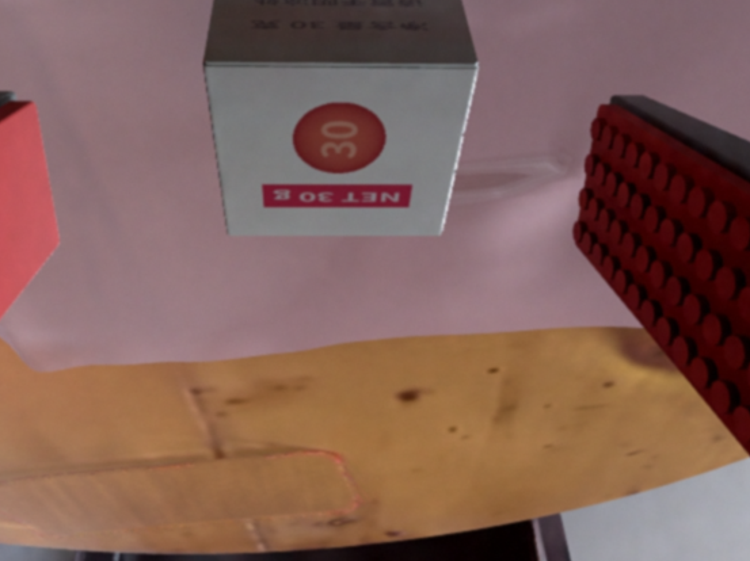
Please check if the fingers are aligned to pixel (429,138) within 0.9 centimeters. Return a boolean.
=> False
Under 1 centimeter from my fingertips to pixel (233,56)? Return a boolean.
=> False
How far does the hand have to reach forward to get level with the small white box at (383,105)? Reply in plain English.
=> Still 0.9 centimeters.
Measured only along the gripper's pointing direction, how far away from the fingertips is pixel (429,138)? Reply in plain English.
=> 1.2 centimeters in the pointing direction.
Lateral offset, tool tip to the small white box? Reply in plain English.
=> From here, 1.1 centimeters to the right.
